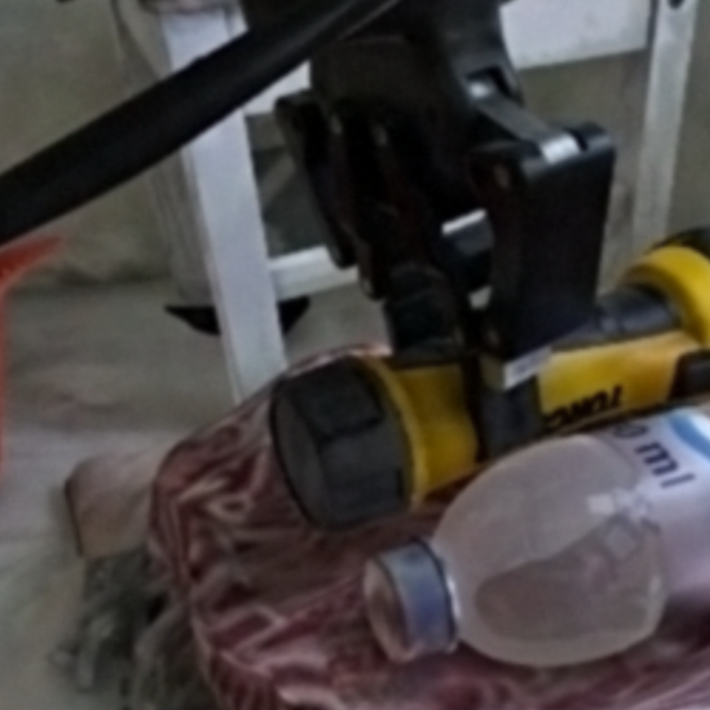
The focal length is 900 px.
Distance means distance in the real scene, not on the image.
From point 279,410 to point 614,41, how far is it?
12.64 inches

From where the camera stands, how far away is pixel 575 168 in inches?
7.51

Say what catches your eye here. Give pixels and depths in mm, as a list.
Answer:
- clear plastic bottle [631,506]: 223 mm

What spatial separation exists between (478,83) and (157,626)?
20.7 cm

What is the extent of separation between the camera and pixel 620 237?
562mm

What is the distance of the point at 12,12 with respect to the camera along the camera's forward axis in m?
0.763

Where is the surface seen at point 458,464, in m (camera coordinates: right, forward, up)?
(0.032, 0.267, -0.033)

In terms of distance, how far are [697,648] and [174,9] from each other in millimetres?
325

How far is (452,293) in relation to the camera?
0.237 metres

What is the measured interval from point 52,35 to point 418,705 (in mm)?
678

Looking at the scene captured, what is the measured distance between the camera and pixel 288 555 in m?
0.300

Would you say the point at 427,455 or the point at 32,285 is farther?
the point at 32,285

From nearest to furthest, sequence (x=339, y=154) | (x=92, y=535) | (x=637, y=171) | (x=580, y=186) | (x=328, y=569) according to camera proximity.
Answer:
(x=580, y=186), (x=339, y=154), (x=328, y=569), (x=92, y=535), (x=637, y=171)

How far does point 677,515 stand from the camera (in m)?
0.225

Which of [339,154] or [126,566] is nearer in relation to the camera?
[339,154]

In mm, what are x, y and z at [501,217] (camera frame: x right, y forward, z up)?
(33, 200, 31)

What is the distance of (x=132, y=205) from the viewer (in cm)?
76.4

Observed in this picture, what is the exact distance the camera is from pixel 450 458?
0.264 metres
